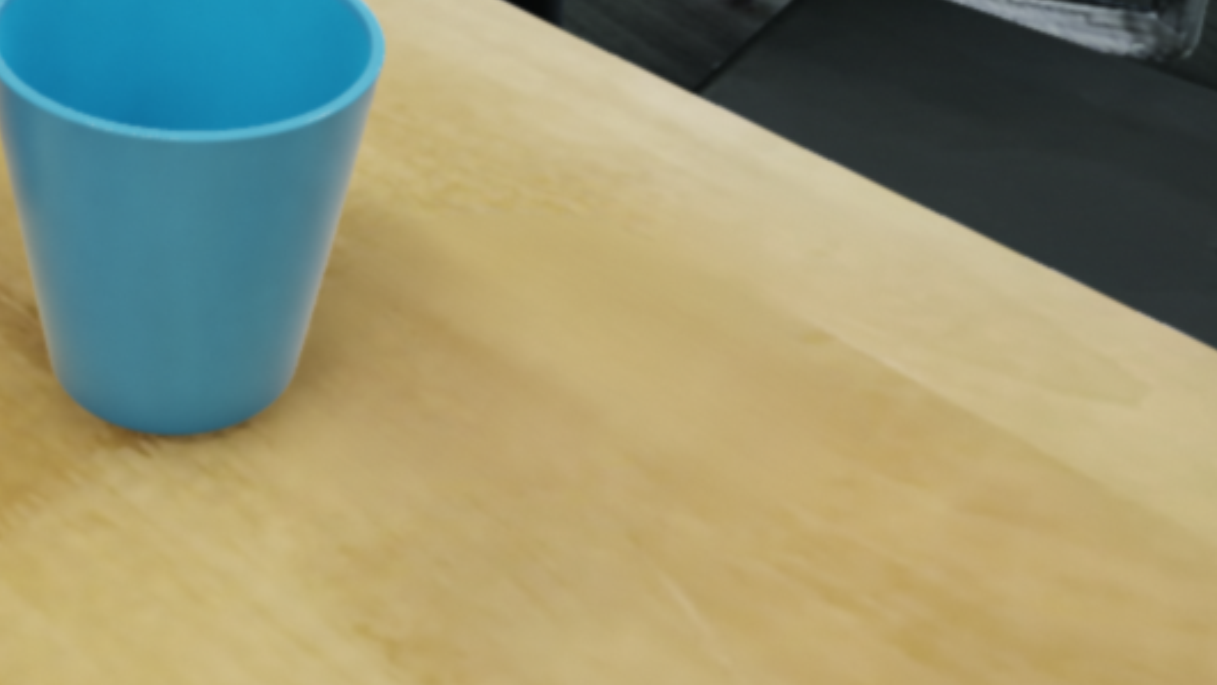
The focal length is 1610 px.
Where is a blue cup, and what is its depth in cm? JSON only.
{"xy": [260, 67], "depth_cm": 34.9}
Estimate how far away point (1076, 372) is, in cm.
38.5
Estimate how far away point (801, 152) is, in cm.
45.5
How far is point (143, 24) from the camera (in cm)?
34.5
